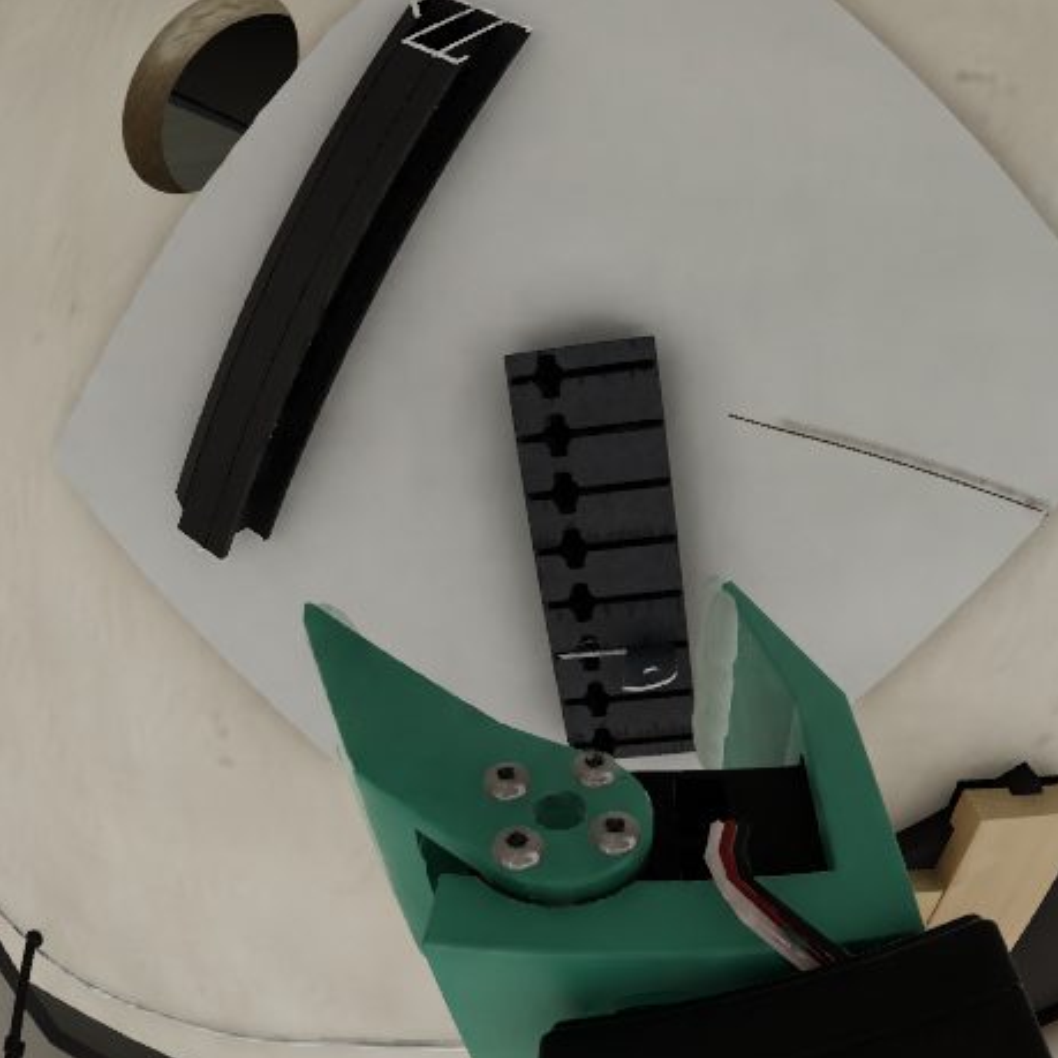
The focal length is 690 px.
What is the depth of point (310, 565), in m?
0.200
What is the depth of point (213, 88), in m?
0.478
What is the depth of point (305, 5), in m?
0.171
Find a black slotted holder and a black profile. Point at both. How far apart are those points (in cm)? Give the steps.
Black slotted holder: pixel (611, 512), depth: about 17.4 cm
Black profile: pixel (402, 134), depth: about 14.4 cm
Offset in the image plane: about 10.5 cm
Depth offset = 17.4 - 14.4 = 3.0 cm
Total distance = sqrt(offset in the image plane^2 + depth offset^2) = sqrt(10.5^2 + 3.0^2) = 10.9 cm
